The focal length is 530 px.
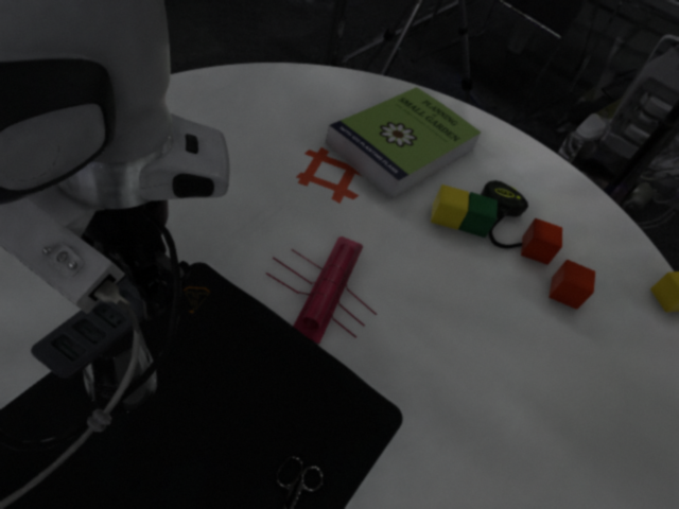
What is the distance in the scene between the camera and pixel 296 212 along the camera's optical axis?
0.887m

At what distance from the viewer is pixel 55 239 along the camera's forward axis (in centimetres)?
37.0

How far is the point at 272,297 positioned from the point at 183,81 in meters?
0.538

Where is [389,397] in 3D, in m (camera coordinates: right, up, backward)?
(0.067, -0.189, -0.706)

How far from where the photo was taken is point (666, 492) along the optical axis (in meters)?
0.694

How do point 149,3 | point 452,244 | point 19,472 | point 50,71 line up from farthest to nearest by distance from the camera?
point 452,244 > point 19,472 > point 149,3 > point 50,71

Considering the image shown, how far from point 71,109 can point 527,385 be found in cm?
67.8

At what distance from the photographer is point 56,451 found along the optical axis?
0.586 m

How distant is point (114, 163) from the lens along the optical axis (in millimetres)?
369

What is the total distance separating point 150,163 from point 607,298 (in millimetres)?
790

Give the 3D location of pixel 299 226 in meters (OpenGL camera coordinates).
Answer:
(-0.065, 0.046, -0.868)

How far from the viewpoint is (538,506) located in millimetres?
651

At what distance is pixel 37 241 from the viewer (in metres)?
0.369

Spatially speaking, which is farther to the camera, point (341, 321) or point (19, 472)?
point (341, 321)

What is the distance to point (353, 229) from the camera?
2.910ft

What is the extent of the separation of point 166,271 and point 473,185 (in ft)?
2.305

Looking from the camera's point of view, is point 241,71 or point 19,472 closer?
point 19,472

